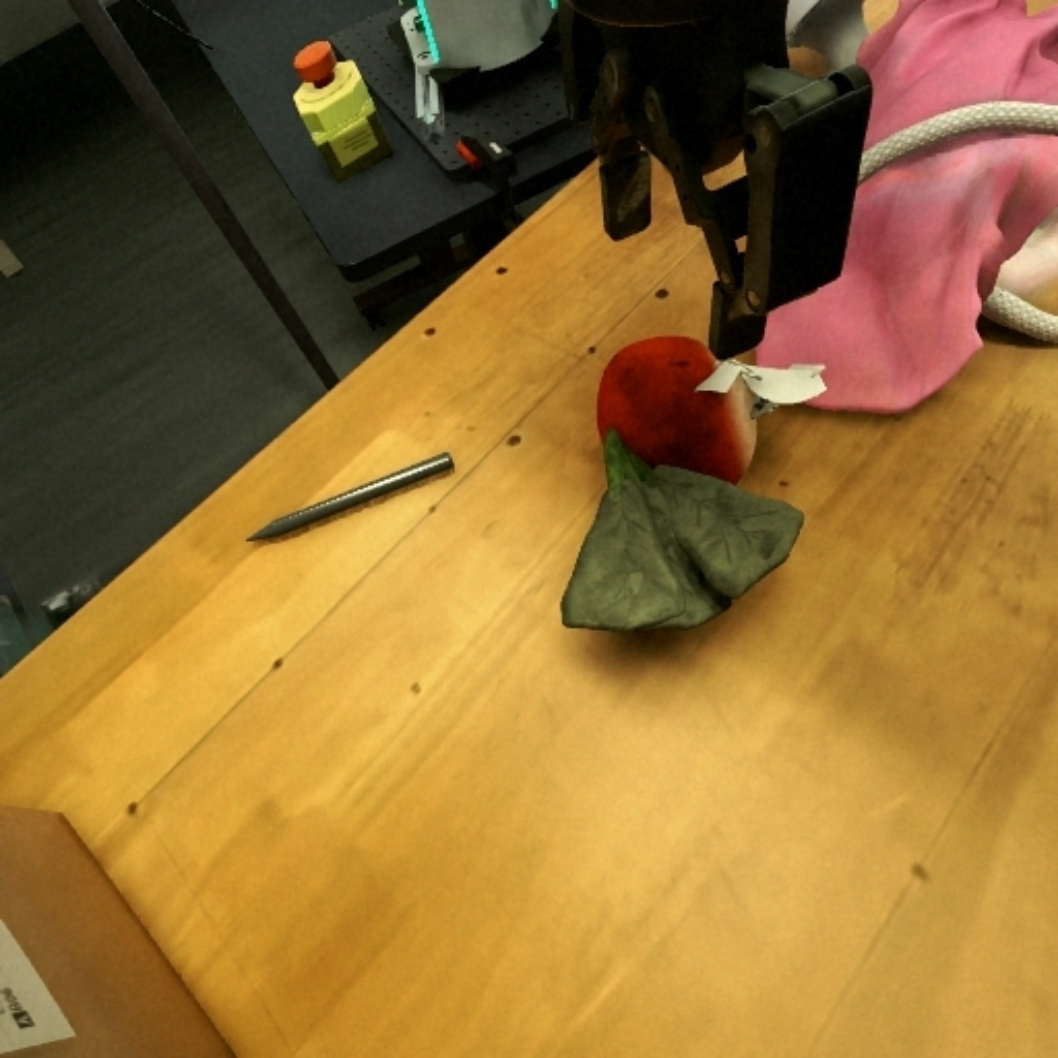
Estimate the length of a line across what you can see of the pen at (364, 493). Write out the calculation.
Real size ≈ 14.4 cm
Endpoints: (246, 540), (452, 458)
Apparent size = √((452 - 246)² + (540 - 458)²) = 222 px
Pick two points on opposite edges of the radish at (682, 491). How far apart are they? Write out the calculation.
Real size ≈ 9.3 cm
Endpoints: (607, 478), (803, 513)
Apparent size = √((803 - 607)² + (513 - 478)²) = 199 px
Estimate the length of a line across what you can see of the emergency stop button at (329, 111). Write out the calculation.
Real size ≈ 7.6 cm
Endpoints: (305, 123), (367, 93)
Apparent size = √((367 - 305)² + (123 - 93)²) = 69 px
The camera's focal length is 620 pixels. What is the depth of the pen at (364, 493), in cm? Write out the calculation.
Distance from the camera = focal length · real size / apparent size = 620 · 14.4 / 222 = 40.2 cm
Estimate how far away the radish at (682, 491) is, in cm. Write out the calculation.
Distance from the camera = focal length · real size / apparent size = 620 · 9.3 / 199 = 29.0 cm
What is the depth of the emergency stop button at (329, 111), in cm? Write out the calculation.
Distance from the camera = focal length · real size / apparent size = 620 · 7.6 / 69 = 68.3 cm
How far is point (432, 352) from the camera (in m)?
0.47
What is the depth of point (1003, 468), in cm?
33.8
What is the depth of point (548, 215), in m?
0.52
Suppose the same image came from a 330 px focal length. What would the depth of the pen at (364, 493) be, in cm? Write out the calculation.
Distance from the camera = focal length · real size / apparent size = 330 · 14.4 / 222 = 21.4 cm
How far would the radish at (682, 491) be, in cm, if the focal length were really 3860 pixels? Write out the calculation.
Distance from the camera = focal length · real size / apparent size = 3860 · 9.3 / 199 = 180.4 cm
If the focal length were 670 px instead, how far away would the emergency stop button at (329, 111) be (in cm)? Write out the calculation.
Distance from the camera = focal length · real size / apparent size = 670 · 7.6 / 69 = 73.8 cm
